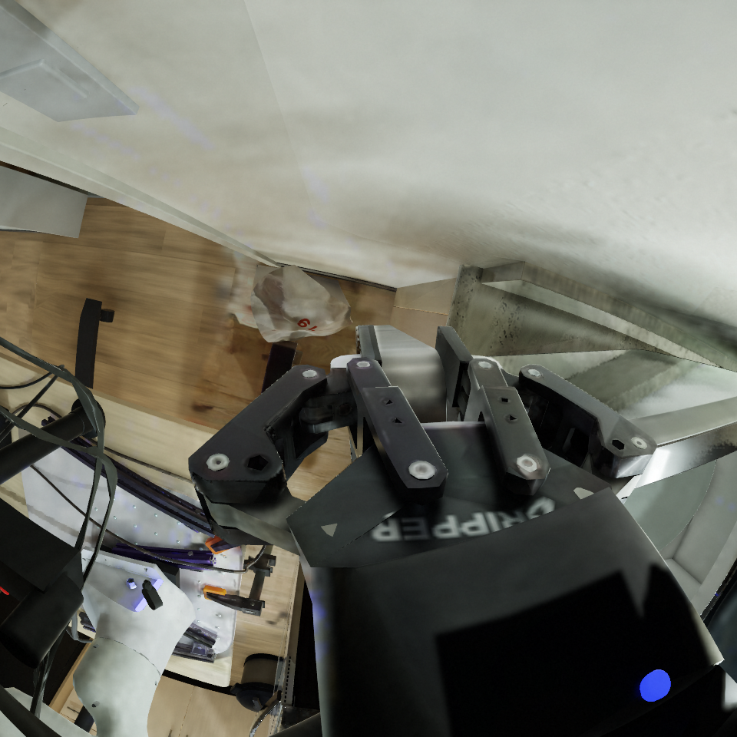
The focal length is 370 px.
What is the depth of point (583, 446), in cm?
11.0
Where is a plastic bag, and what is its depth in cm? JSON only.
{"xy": [273, 303], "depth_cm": 93.5}
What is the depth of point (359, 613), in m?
0.04
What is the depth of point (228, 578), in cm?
50.8
